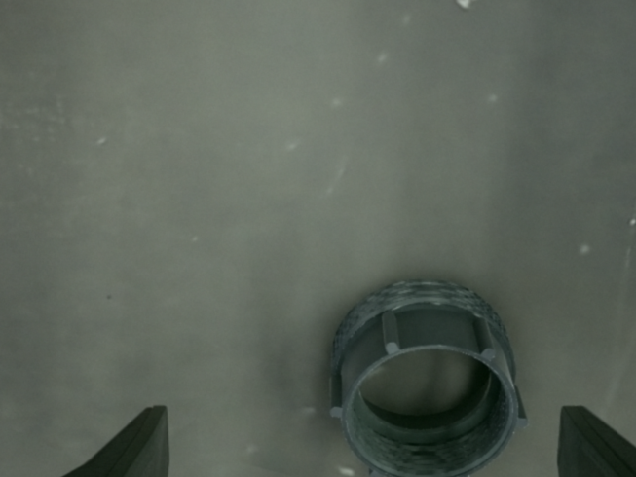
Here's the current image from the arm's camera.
**Question:** Which is at less depth: point (x=386, y=348) or point (x=388, y=420)?
**Answer:** point (x=386, y=348)

**Question:** Which is at less depth: point (x=110, y=435) or point (x=562, y=49)?
**Answer:** point (x=562, y=49)

**Question:** Which is at less depth: point (x=587, y=82) or point (x=214, y=326)?
**Answer:** point (x=587, y=82)

**Question:** How far off is point (x=38, y=228) from whoever took this picture? In m, please.
**Answer:** 0.265

**Question:** If I'm looking through this camera, how far away is the dark grey pipe ring at (x=410, y=304)? In m, please.
**Answer:** 0.260

